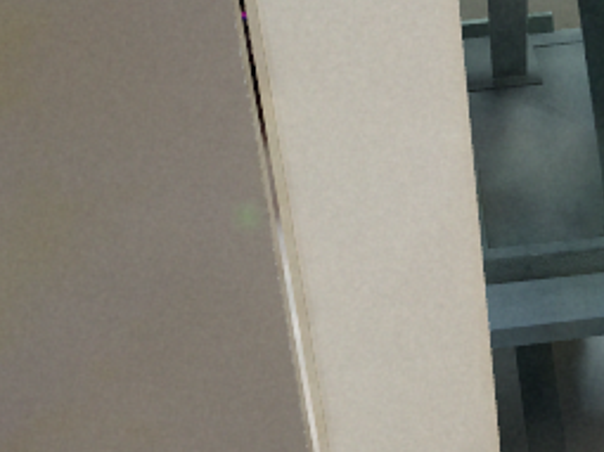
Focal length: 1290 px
What is the depth value of the spot at pixel (422, 294)?
19.1 inches
i need the depth for the spot at pixel (121, 247)
18.3 inches
I need to know if the spot at pixel (292, 263) is closer than 8.9 inches to the camera.
Nope
